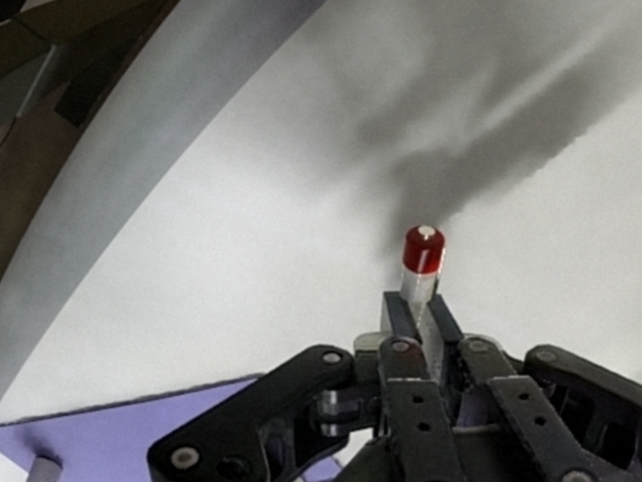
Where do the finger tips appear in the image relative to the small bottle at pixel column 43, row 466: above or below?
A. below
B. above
B
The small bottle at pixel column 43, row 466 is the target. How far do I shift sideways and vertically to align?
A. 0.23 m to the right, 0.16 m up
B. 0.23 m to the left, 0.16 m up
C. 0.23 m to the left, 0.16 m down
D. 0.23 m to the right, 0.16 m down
C
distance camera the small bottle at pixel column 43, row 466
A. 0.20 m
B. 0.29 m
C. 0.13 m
B
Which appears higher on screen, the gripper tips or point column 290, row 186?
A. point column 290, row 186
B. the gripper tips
A
